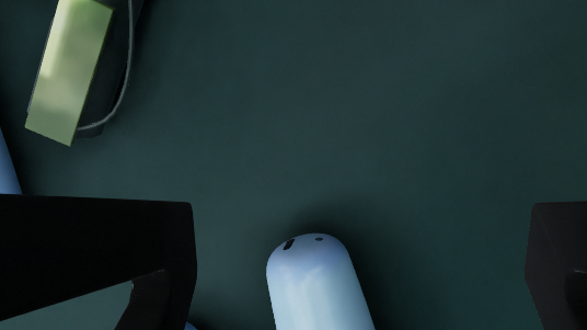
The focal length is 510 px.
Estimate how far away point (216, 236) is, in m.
0.21
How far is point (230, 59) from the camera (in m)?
0.18
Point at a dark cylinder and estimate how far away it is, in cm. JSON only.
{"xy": [76, 67], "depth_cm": 16.6}
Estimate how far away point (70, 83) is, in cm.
16.9
